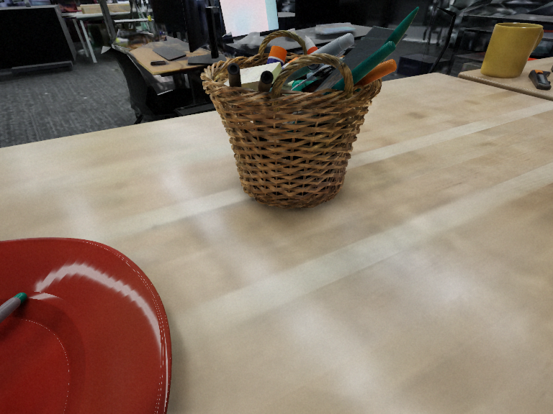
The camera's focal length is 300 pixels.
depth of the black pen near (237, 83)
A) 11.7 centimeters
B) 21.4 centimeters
B
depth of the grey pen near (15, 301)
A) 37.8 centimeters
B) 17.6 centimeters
B
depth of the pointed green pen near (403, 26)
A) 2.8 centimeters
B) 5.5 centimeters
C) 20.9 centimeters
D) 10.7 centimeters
C
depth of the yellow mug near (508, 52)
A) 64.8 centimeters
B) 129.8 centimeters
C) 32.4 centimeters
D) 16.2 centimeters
A
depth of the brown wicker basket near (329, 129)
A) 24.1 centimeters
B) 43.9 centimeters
A
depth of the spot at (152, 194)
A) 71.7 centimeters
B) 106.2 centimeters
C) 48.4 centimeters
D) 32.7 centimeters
D
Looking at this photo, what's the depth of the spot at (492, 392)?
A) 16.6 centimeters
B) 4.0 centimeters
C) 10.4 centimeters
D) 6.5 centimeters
A
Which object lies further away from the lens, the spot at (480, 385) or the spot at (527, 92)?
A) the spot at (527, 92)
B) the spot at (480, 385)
A
